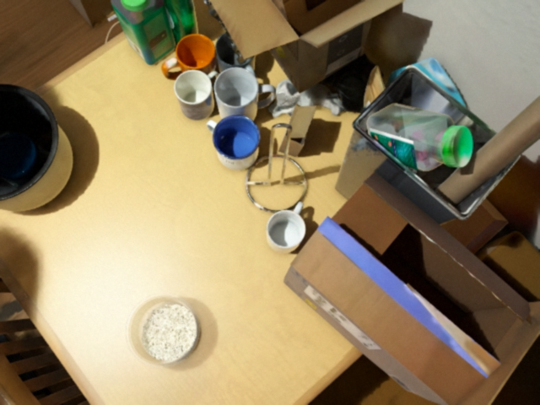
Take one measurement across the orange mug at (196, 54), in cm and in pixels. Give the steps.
Actual size ≈ 10.1 cm
Opposite edges: (168, 59), (215, 51)
Size in the image = √((215 − 168)² + (59 − 51)²) = 48 px
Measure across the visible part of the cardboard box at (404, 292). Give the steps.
Actual size ≈ 33.5 cm
Opposite edges: (319, 225), (510, 375)
Size in the image = √((510 − 319)² + (375 − 225)²) = 243 px
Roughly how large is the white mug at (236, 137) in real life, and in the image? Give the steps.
Actual size ≈ 12.1 cm
Opposite edges: (228, 115), (247, 167)
Size in the image = √((247 − 228)² + (167 − 115)²) = 55 px
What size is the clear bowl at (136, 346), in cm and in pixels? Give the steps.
Actual size ≈ 13.8 cm
Opposite edges: (162, 292), (162, 368)
Size in the image = 368 − 292 = 76 px
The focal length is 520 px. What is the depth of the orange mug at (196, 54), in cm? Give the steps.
Depth = focal length × actual size / size in the image = 520 × 10.1 / 48 = 109.4 cm
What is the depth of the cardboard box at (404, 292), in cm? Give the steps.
Depth = focal length × actual size / size in the image = 520 × 33.5 / 243 = 71.7 cm
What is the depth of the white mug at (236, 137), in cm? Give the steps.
Depth = focal length × actual size / size in the image = 520 × 12.1 / 55 = 114.4 cm
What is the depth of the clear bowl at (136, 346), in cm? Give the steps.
Depth = focal length × actual size / size in the image = 520 × 13.8 / 76 = 94.4 cm
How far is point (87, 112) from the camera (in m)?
1.168
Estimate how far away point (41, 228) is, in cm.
109.8
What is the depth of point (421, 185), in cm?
77.4
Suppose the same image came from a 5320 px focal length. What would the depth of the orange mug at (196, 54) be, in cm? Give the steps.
Depth = focal length × actual size / size in the image = 5320 × 10.1 / 48 = 1119.4 cm
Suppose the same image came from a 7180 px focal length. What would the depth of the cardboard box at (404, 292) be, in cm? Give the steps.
Depth = focal length × actual size / size in the image = 7180 × 33.5 / 243 = 989.8 cm
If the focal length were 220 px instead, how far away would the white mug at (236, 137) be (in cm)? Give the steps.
Depth = focal length × actual size / size in the image = 220 × 12.1 / 55 = 48.4 cm
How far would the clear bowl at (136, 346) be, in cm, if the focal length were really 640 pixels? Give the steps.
Depth = focal length × actual size / size in the image = 640 × 13.8 / 76 = 116.2 cm
